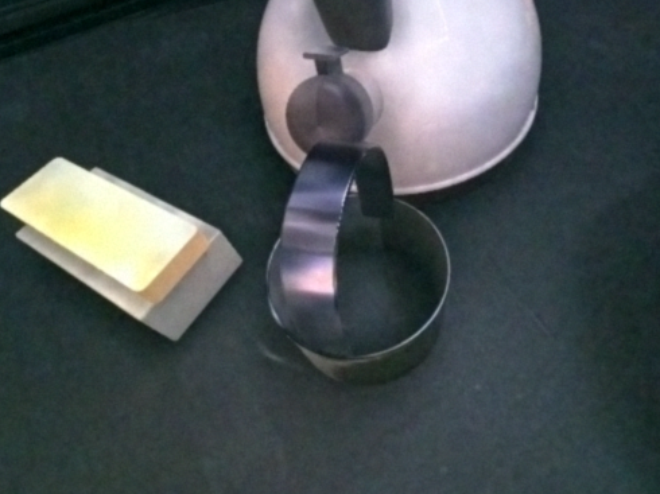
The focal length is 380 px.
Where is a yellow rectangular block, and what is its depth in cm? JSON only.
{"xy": [152, 240], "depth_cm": 12.0}
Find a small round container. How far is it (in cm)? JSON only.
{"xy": [306, 218], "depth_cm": 7.2}
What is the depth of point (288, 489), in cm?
11.0
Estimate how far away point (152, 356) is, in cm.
13.5
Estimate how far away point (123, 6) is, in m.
0.265
